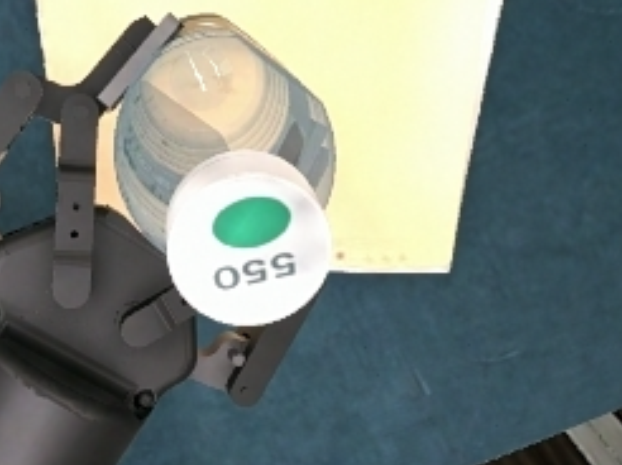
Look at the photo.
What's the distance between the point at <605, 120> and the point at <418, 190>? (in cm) 10.0 centimeters
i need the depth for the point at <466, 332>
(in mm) 420 millimeters
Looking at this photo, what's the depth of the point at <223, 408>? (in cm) 41.3 centimeters
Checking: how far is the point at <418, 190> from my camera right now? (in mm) 374 millimeters
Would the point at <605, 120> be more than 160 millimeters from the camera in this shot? yes
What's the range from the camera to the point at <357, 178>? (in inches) 14.4 inches
